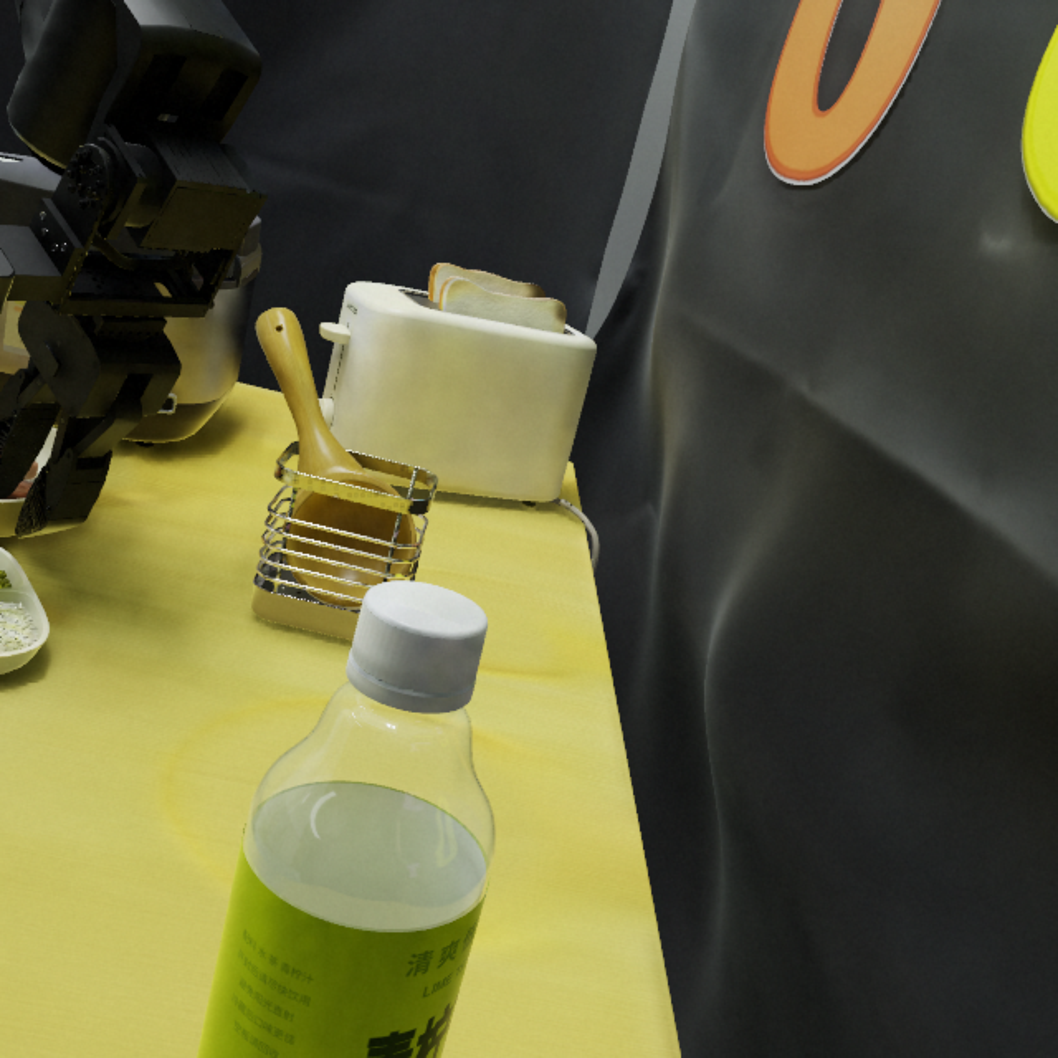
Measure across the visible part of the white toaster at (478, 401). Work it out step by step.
Actual span ≈ 23.3 cm
Edge pixels: (329, 366), (576, 425)
Apparent span = √((576 − 329)² + (425 − 366)²) = 254 px
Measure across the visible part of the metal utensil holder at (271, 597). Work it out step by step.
Actual span ≈ 9.8 cm
Edge pixels: (264, 524), (418, 561)
Apparent span = √((418 − 264)² + (561 − 524)²) = 158 px
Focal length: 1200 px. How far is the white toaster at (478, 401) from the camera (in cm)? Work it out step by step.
Depth = focal length × actual span / apparent span = 1200 × 23.3 / 254 = 110.1 cm
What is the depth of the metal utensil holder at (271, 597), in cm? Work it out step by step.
Depth = focal length × actual span / apparent span = 1200 × 9.8 / 158 = 74.4 cm
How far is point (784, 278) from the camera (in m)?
1.07
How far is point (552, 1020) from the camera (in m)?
0.48
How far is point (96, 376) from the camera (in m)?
0.66
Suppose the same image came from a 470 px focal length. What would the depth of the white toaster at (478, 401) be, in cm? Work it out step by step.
Depth = focal length × actual span / apparent span = 470 × 23.3 / 254 = 43.1 cm
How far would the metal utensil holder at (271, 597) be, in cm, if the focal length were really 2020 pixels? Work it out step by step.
Depth = focal length × actual span / apparent span = 2020 × 9.8 / 158 = 125.3 cm
